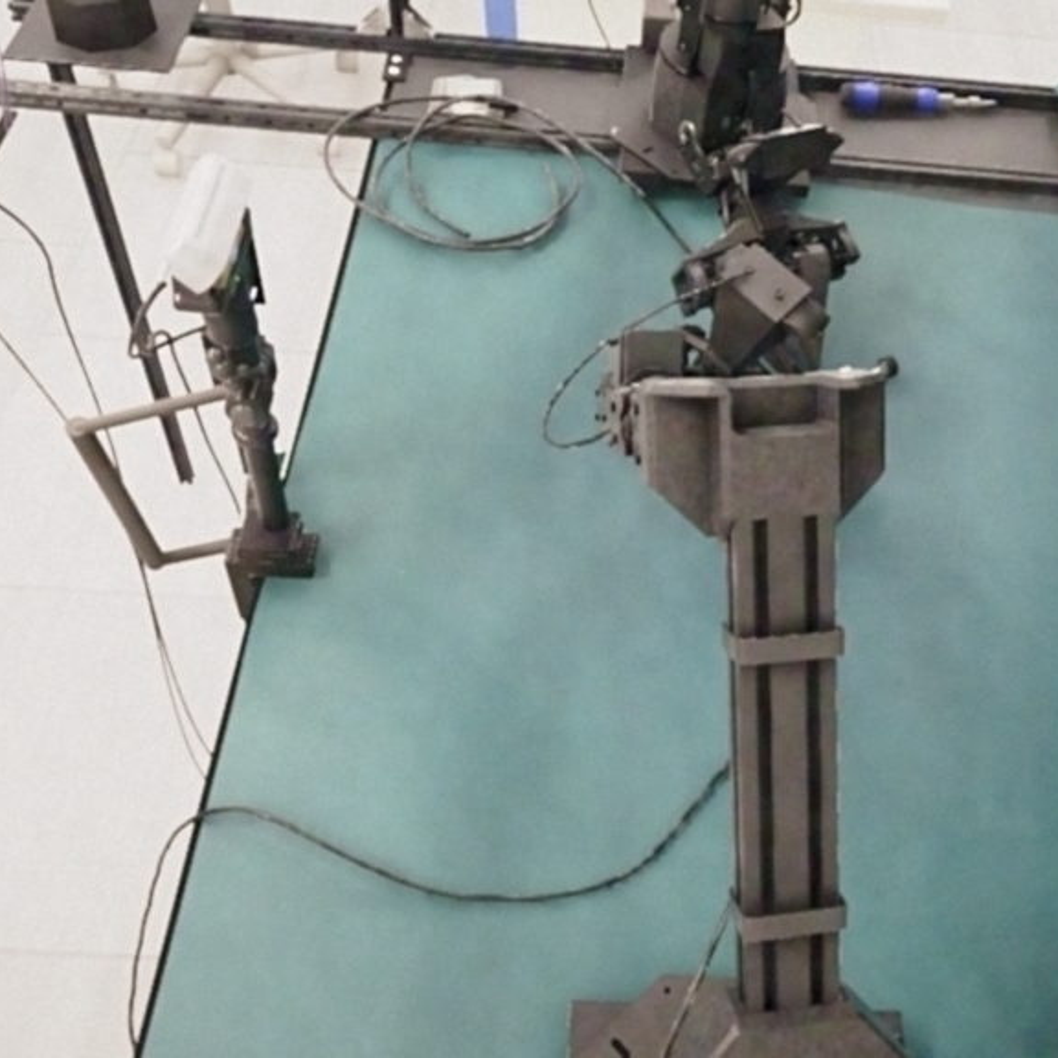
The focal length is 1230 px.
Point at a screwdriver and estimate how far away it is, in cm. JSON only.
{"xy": [855, 94], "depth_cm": 126.8}
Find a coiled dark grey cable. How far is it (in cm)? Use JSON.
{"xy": [564, 151], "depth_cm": 115.7}
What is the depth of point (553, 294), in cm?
106.8
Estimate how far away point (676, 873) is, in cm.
75.0
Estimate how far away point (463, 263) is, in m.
1.08
